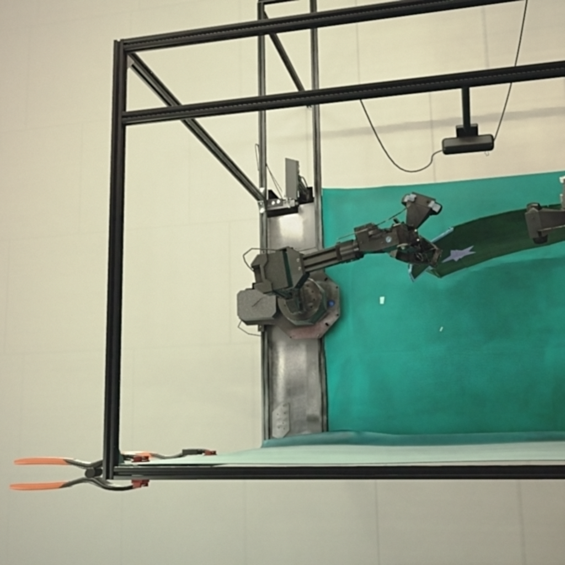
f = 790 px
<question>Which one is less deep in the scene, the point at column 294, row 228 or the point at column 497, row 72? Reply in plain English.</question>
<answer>The nearer one is the point at column 497, row 72.</answer>
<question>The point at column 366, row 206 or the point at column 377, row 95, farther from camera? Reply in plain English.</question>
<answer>That's the point at column 366, row 206.</answer>
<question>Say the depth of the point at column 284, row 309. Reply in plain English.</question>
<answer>The point at column 284, row 309 sits about 2.18 m away.</answer>
